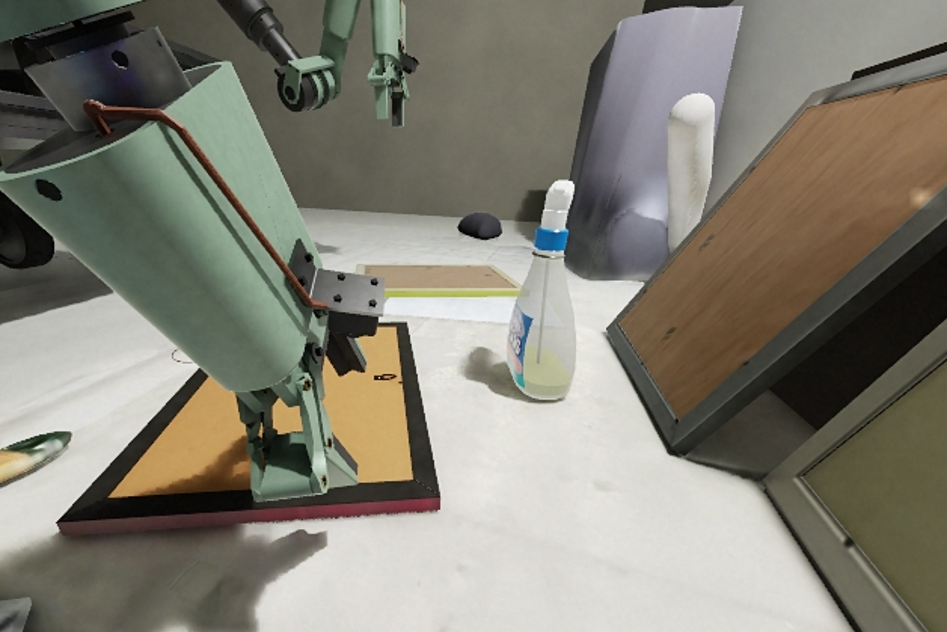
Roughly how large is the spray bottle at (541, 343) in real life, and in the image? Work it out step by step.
Real span ≈ 15.6 cm
Edges: (541, 250), (541, 399)
Span in the image = 399 − 250 = 149 px
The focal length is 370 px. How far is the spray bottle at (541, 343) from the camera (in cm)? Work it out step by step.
Depth = focal length × real span ÷ span in the image = 370 × 15.6 ÷ 149 = 38.7 cm
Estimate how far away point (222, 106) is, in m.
0.128
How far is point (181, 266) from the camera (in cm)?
10.9
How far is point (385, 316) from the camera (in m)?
0.635
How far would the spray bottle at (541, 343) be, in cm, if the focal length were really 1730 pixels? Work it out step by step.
Depth = focal length × real span ÷ span in the image = 1730 × 15.6 ÷ 149 = 181.1 cm
